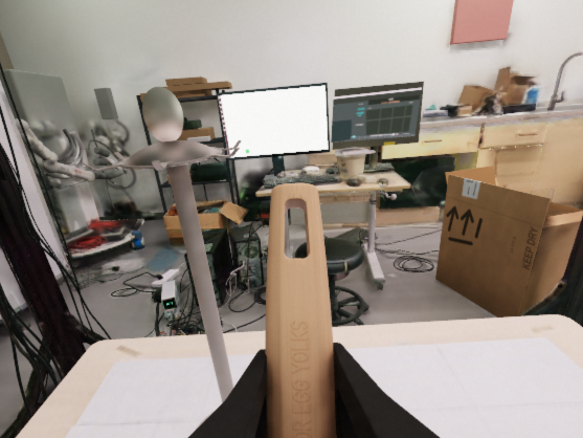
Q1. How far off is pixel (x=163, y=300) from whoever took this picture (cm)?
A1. 160.2 centimetres from the camera.

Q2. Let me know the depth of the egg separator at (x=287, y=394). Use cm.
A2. 9.3 centimetres or so.

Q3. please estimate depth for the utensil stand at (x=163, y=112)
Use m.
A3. Maybe 0.237 metres.

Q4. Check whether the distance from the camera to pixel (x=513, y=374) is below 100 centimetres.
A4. Yes.

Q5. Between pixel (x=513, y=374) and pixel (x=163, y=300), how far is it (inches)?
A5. Around 60.5 inches.

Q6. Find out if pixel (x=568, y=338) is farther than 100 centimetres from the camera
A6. No.

